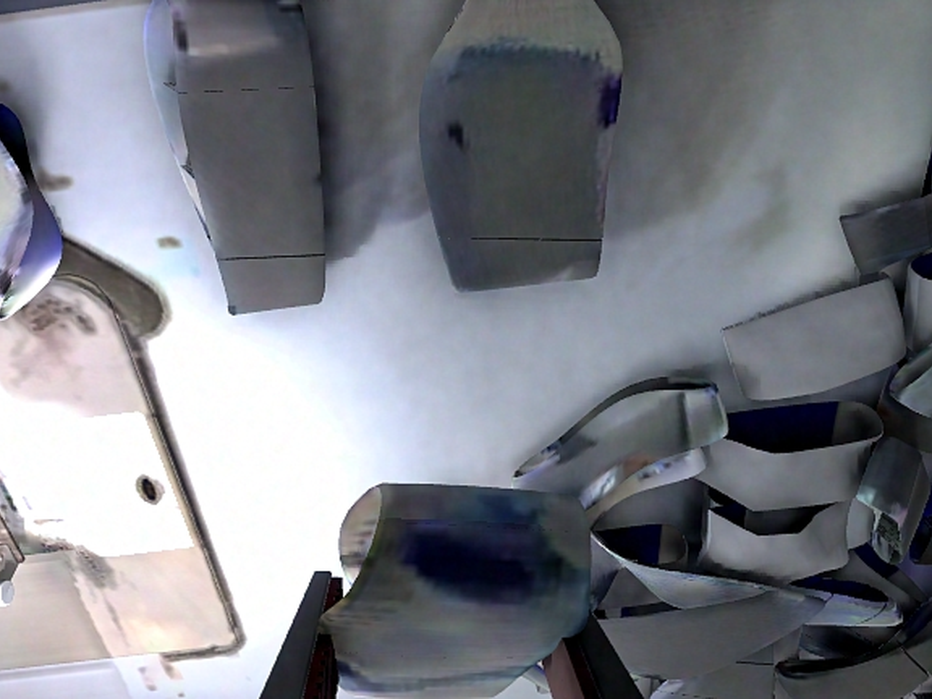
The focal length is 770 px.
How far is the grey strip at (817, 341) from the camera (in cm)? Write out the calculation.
True span ≈ 3.0 cm
Edges: (803, 304), (835, 386)
Span in pixels = √((835 − 803)² + (386 − 304)²) = 88 px
Distance = focal length × true span ÷ span in pixels = 770 × 3.0 ÷ 88 = 26.2 cm
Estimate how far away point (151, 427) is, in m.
0.28
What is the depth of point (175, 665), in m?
0.35
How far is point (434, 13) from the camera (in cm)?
21.0
